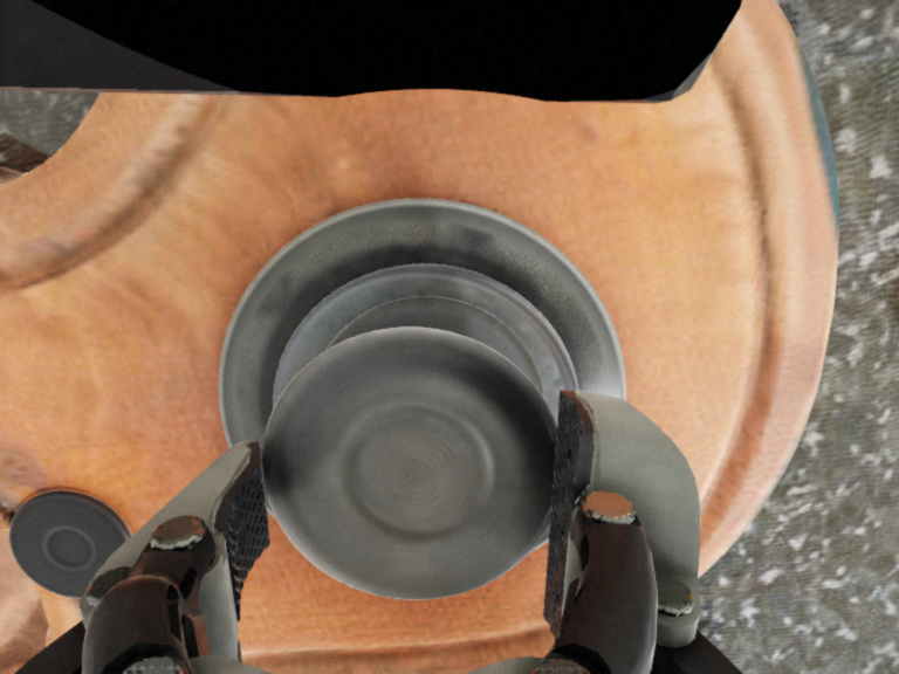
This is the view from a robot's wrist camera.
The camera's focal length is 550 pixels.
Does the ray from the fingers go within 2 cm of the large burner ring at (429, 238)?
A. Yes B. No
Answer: B. No
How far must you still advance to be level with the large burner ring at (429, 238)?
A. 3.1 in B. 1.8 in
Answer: B. 1.8 in
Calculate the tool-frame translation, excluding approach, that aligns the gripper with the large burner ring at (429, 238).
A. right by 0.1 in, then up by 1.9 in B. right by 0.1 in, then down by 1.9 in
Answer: A. right by 0.1 in, then up by 1.9 in
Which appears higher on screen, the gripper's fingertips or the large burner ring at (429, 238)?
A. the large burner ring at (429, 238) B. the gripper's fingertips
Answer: A. the large burner ring at (429, 238)
